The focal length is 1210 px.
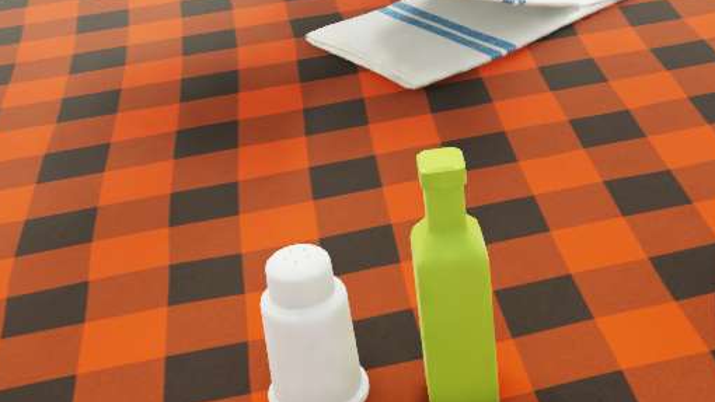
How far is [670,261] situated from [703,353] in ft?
0.246

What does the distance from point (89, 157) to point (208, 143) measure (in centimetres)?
7.4

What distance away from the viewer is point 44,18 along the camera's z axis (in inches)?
39.24

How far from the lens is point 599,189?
2.183 ft

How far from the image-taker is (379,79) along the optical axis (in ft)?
2.707

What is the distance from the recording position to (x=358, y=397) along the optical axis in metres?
0.531

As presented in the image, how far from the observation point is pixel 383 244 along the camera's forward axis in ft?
2.110

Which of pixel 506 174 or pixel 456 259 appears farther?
pixel 506 174

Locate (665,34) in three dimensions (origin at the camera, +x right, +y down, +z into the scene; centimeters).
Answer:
(21.7, -11.8, 83.7)

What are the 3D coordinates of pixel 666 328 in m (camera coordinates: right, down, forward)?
(0.143, 0.059, 0.552)

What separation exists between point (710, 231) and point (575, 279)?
8.1 centimetres

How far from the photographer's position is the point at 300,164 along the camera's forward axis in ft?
2.399

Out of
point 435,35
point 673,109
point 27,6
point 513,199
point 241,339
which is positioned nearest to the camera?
point 241,339

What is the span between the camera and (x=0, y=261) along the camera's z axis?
2.214 feet

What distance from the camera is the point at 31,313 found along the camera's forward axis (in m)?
0.627

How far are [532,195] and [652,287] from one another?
0.360ft

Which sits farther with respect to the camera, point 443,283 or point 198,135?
point 198,135
